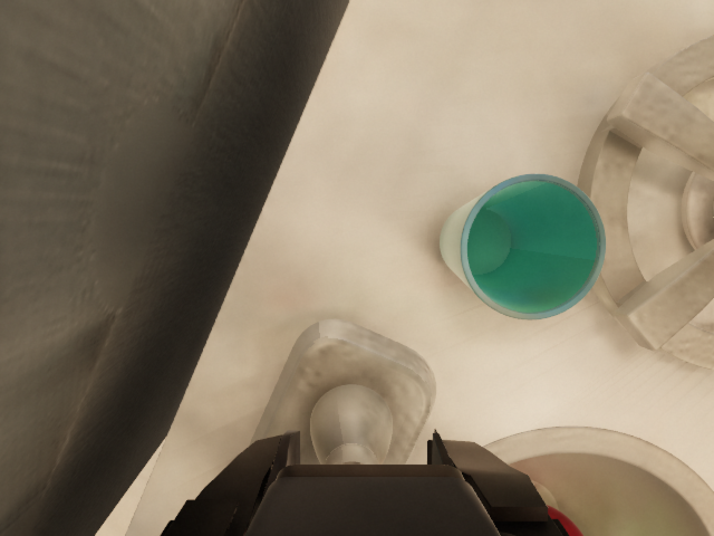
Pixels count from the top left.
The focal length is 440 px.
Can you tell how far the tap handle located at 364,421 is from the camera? 139 mm
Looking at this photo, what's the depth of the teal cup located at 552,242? 143 mm
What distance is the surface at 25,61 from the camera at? 105 mm
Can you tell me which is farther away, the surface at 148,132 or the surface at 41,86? the surface at 148,132
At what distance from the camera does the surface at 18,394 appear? 169 mm
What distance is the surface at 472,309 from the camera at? 176 mm
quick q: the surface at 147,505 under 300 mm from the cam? yep
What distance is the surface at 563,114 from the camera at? 170 mm
